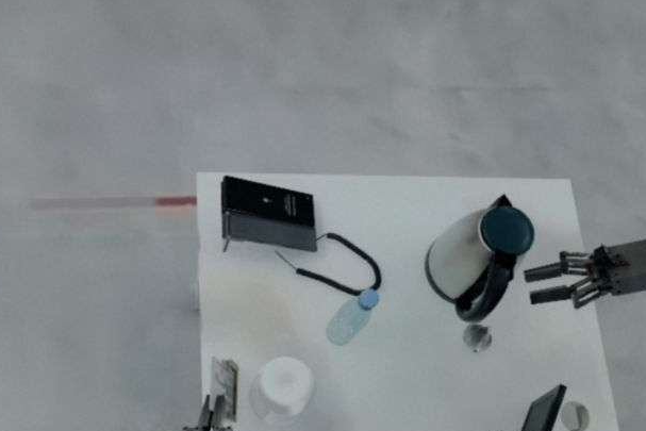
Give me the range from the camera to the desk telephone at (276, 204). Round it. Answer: Roughly 130 cm.
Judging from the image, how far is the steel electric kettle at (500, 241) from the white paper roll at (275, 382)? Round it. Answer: Roughly 45 cm.
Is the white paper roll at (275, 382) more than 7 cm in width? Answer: Yes.
